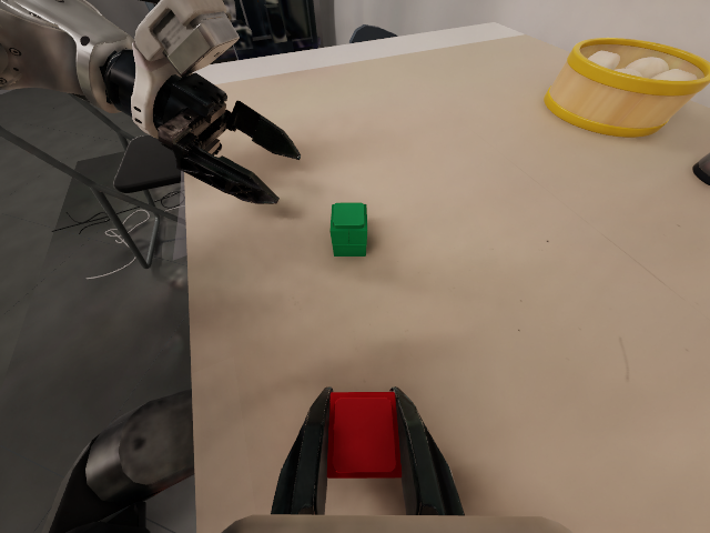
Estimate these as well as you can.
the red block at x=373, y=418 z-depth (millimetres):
103
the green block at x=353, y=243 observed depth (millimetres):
207
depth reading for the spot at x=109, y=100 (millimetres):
180
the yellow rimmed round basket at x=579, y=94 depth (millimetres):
328
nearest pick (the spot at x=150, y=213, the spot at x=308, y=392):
spot at x=308, y=392
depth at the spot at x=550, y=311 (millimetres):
194
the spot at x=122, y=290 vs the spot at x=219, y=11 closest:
spot at x=219, y=11
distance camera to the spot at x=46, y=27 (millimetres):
147
